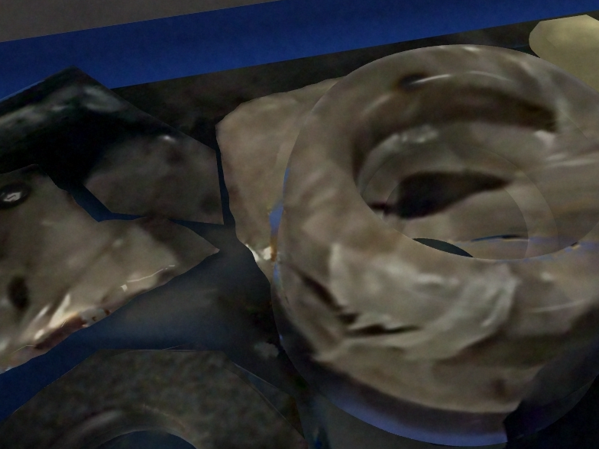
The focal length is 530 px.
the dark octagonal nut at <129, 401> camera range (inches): 7.2
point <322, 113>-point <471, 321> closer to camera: point <471, 321>
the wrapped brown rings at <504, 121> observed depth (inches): 8.1
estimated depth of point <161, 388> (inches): 7.3
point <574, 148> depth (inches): 7.3
